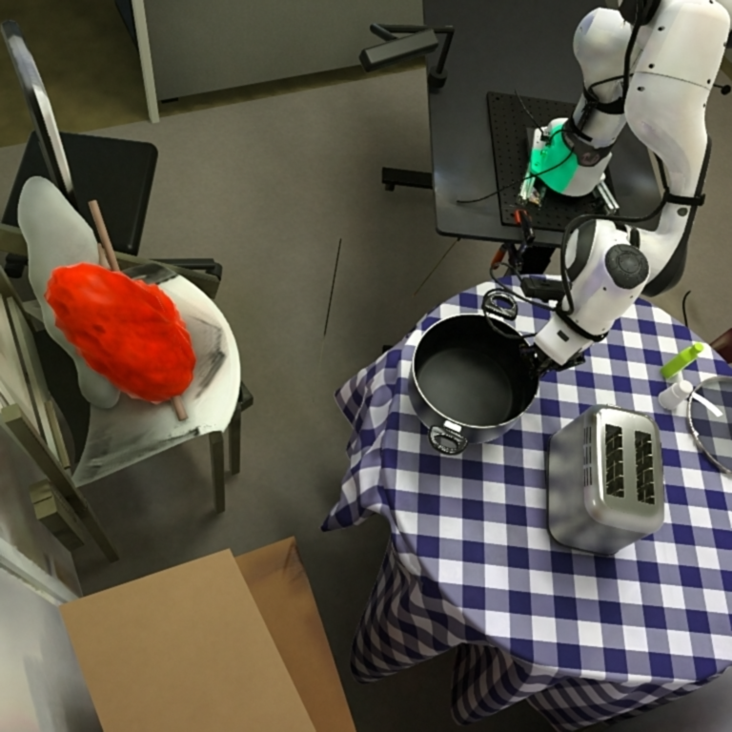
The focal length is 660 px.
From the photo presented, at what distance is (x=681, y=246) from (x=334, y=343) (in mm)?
1426

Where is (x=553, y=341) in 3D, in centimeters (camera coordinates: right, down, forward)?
(30.0, -3.9, 106.0)

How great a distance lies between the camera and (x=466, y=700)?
4.785 feet

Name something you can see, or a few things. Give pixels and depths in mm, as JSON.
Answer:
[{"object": "black pot", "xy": [486, 368], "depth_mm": 1357}, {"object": "white container", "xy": [667, 398], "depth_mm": 1427}, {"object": "silver toaster", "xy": [620, 462], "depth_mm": 1165}, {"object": "green bottle", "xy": [685, 354], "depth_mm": 1414}]

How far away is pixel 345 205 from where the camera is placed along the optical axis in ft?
8.615

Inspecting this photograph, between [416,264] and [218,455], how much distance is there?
1.280 meters

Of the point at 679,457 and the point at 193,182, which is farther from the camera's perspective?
the point at 193,182

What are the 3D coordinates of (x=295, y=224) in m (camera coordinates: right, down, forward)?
(-0.269, -0.544, 2.539)

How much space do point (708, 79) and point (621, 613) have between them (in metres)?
0.905

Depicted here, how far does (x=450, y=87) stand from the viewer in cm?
176.6

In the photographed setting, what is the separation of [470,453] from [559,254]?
1.618m

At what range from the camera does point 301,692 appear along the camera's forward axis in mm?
1054

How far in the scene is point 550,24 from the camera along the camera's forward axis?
6.515 ft

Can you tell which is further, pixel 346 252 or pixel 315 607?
pixel 346 252

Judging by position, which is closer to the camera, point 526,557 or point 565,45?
point 526,557

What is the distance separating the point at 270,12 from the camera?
2.478 m

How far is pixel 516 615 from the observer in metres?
1.182

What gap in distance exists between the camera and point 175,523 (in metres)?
1.939
